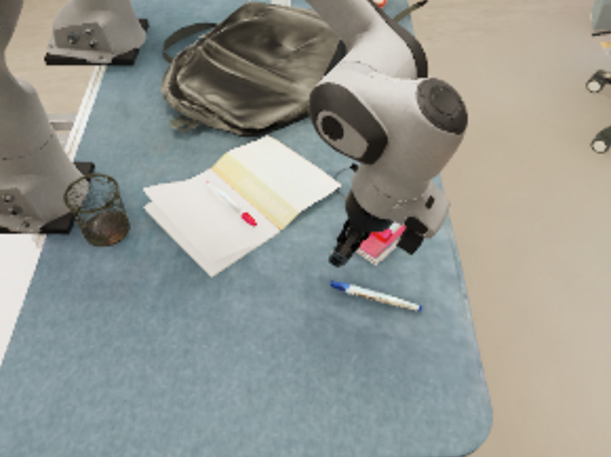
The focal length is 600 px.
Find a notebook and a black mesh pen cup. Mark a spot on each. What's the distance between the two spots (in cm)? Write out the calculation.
Notebook: at (218, 232), depth ≈ 102.7 cm
Black mesh pen cup: at (106, 234), depth ≈ 105.4 cm
Difference in the image plane ≈ 19.9 cm
Depth difference = 105.4 − 102.7 = 2.7 cm
Straight-line distance = √(difference in the image plane² + depth difference²) = √(19.9² + 2.7²) = 20.1 cm
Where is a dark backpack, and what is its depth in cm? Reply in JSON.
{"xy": [258, 64], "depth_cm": 124.7}
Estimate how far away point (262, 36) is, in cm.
130.4
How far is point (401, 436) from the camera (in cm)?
81.8
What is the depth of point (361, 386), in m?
0.866
